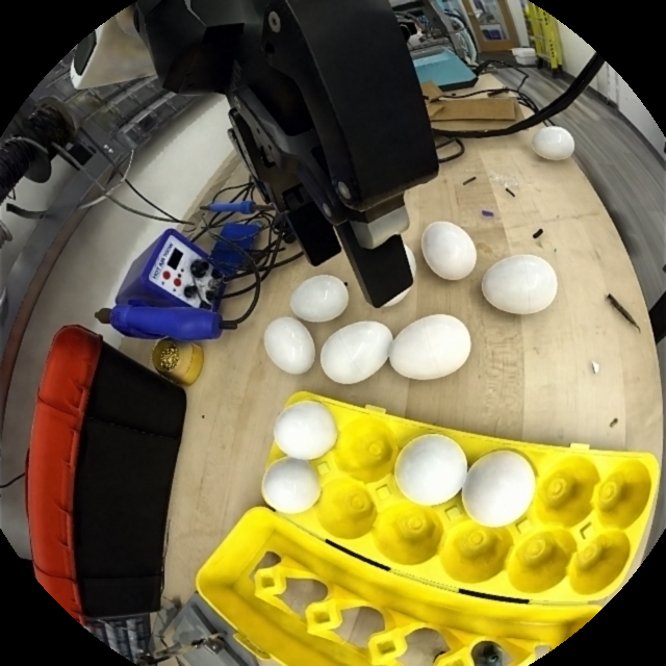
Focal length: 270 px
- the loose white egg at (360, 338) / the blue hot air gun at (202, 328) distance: 18.7 cm.
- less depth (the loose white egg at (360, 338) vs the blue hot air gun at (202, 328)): The loose white egg.
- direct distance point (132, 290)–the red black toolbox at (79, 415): 18.7 cm.
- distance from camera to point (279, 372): 27.8 cm.
